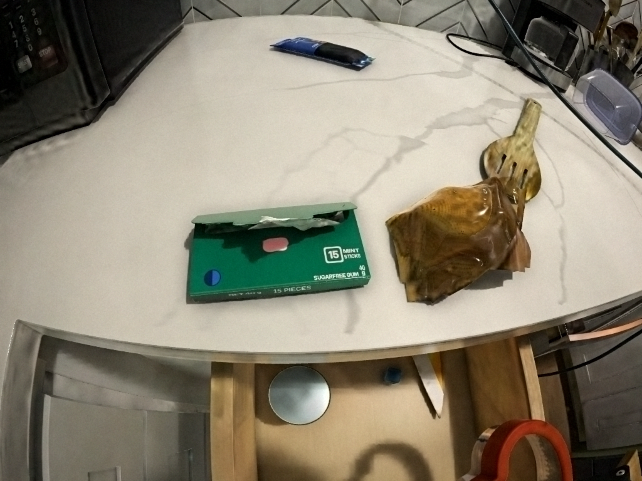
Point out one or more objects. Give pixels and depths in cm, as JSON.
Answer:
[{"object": "round jar", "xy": [299, 399], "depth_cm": 22.9}, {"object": "heart shaped biscuit cutter", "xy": [499, 446], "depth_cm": 12.3}, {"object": "clear container", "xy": [612, 99], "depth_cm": 27.5}, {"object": "green box", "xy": [251, 258], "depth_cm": 13.8}, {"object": "wooden spoon", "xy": [523, 157], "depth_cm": 22.2}]

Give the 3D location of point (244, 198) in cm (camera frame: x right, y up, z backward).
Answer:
(-4.8, 2.7, -17.7)

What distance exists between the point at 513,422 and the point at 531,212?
0.162 metres

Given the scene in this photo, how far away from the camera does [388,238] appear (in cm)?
16.6

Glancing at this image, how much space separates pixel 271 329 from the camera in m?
0.132

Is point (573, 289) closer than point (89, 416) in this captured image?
Yes

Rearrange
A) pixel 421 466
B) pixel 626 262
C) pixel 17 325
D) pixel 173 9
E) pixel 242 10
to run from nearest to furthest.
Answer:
pixel 17 325, pixel 626 262, pixel 421 466, pixel 173 9, pixel 242 10

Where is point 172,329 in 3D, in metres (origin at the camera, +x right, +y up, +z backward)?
(-0.075, -0.045, -0.127)

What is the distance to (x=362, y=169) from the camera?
19.9cm

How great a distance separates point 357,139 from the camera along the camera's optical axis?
21.9cm

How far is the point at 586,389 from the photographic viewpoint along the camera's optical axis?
0.714 metres

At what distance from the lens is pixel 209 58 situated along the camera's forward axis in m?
0.319

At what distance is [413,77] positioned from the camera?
12.08 inches

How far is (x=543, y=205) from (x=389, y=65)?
0.852 feet

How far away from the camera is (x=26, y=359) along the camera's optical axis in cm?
11.4

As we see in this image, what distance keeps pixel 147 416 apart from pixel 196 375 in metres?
0.216

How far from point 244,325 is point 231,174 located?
107 mm
